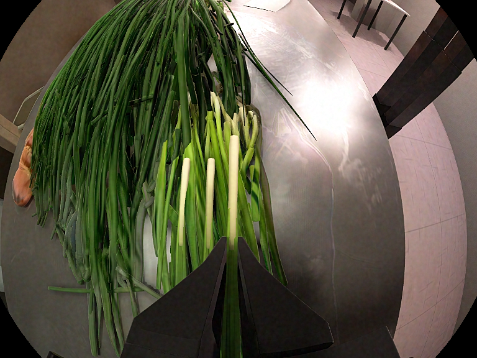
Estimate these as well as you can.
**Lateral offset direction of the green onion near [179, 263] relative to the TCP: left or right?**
left

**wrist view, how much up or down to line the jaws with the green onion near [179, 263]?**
down by 35 mm

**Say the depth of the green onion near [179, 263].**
131 mm

